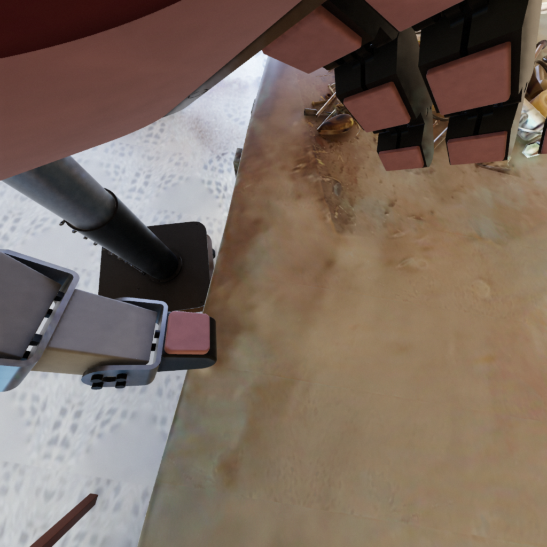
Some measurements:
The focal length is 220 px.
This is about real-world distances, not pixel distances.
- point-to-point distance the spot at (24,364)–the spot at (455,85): 18.4 centimeters
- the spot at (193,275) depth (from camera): 125.4 centimeters
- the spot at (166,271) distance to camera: 116.5 centimeters
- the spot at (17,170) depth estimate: 3.4 centimeters
